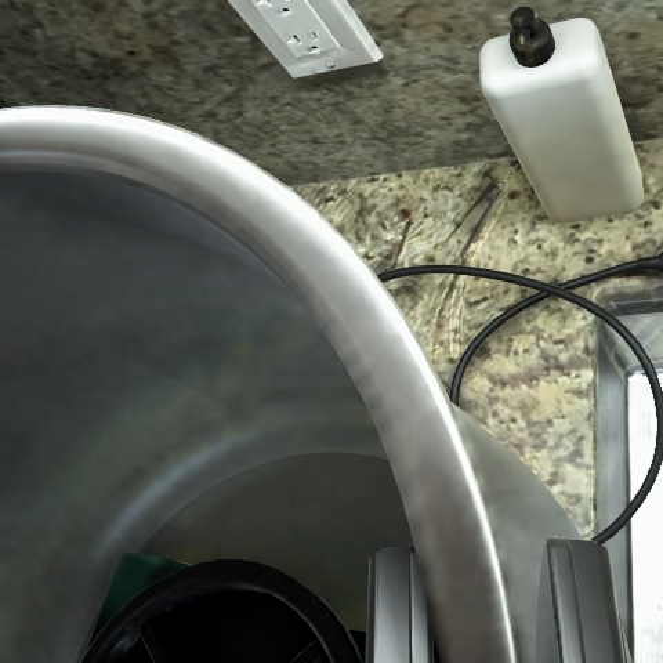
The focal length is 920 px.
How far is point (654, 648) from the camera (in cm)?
71.1
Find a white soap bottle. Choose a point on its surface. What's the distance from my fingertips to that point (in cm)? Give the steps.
Where the fingertips would meet: at (486, 611), depth ≈ 11.1 cm
White soap bottle: at (590, 137), depth ≈ 58.6 cm
Ahead = object depth - fingertip depth = 58.6 - 11.1 = 47.5 cm
Right of the fingertips ≈ 8.9 cm
Down from the fingertips ≈ -15.8 cm
Straight-line distance = sqrt(ahead^2 + right^2 + down^2) = sqrt(47.5^2 + 8.9^2 + (-15.8)^2) = 50.8 cm
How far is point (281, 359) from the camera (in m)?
0.231
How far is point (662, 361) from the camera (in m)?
0.777
